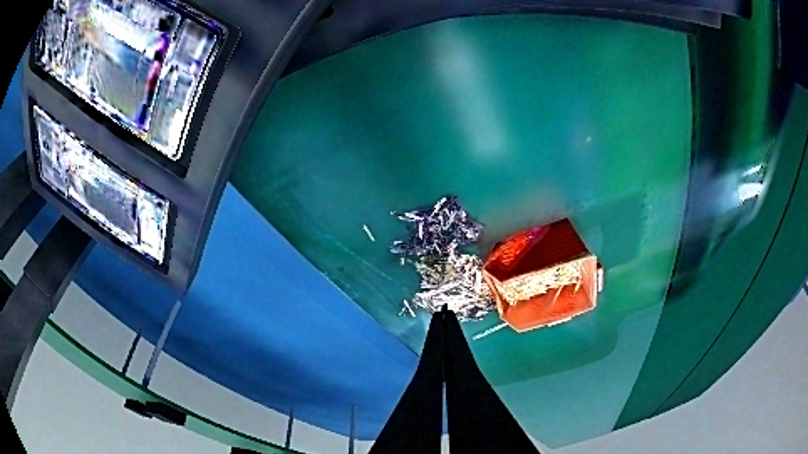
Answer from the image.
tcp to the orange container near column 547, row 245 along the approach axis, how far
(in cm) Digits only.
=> 16.6
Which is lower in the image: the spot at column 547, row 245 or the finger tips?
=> the finger tips
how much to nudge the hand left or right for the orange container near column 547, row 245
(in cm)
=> 12.3 right
